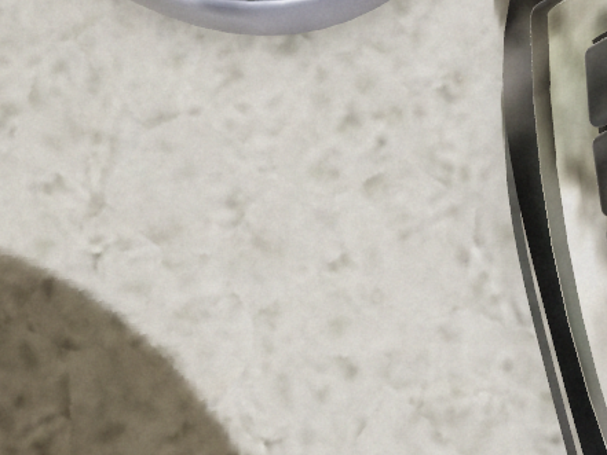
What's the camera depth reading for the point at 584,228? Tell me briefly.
Approximately 38 cm.
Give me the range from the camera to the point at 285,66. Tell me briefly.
Around 47 cm.
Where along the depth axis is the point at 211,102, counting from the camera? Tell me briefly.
It's roughly 47 cm from the lens.
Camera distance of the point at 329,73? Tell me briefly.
46 cm, roughly.
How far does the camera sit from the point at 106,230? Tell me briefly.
It's about 46 cm away.
